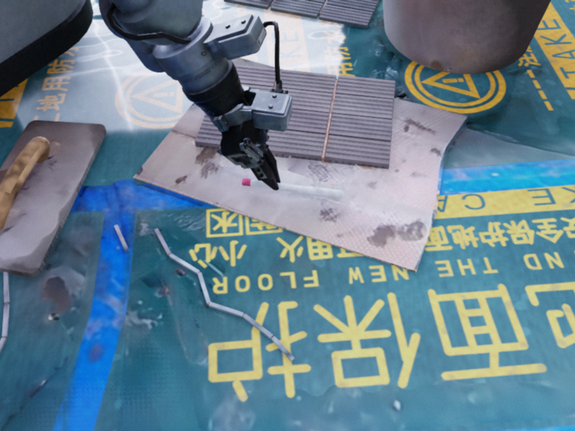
Identify the one closer to the camera: the plastering float @ [12, 217] or the spot at [366, 110]. the plastering float @ [12, 217]
Please tell me whether the spot at [169, 48] or the spot at [362, 204] is farther from the camera. the spot at [362, 204]
Taking the segmented strip @ [6, 275] as the reference, how far behind it is the spot at [467, 48] in depth? Round it. around 21 cm
how far away is the plastering float @ [12, 217] from the segmented strip @ [6, 275]
Round it. around 9 cm
Less than 200 cm between the lens and the spot at [343, 12]? yes
